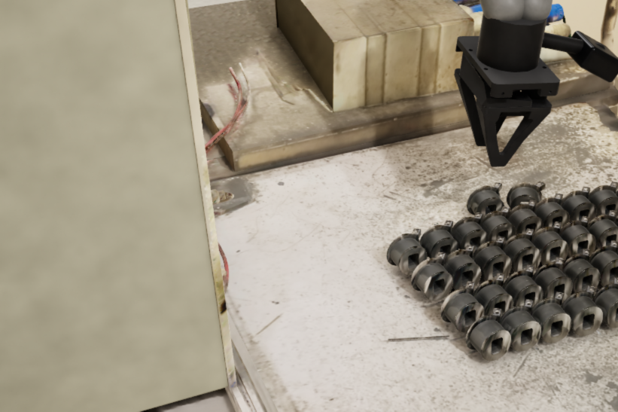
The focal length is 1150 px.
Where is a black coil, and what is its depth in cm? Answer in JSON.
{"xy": [520, 324], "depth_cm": 95.6}
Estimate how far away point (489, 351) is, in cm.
95.4
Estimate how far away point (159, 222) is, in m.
0.811
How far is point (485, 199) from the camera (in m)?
1.115
